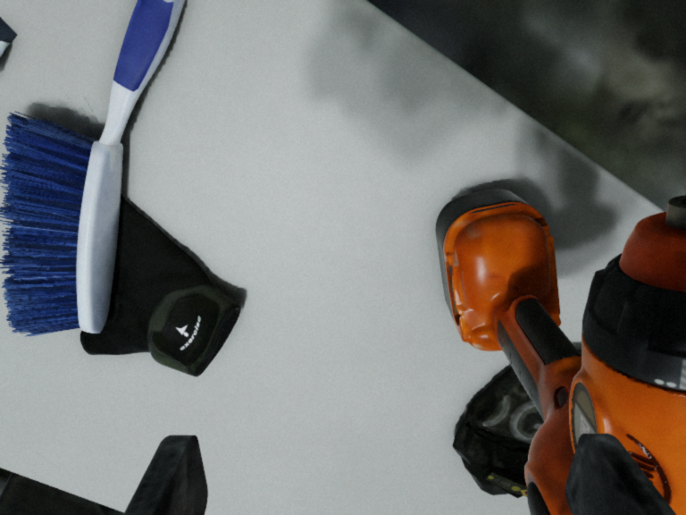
camera range to the spot at (176, 429) - 45.5 cm
farther from lens, the spot at (405, 81) or the spot at (317, 342) - the spot at (317, 342)
distance from the spot at (176, 429) to the spot at (317, 342) - 19.3 cm
lens-to-spot at (670, 392) distance - 11.6 cm
the spot at (489, 260) distance from lens - 29.4 cm
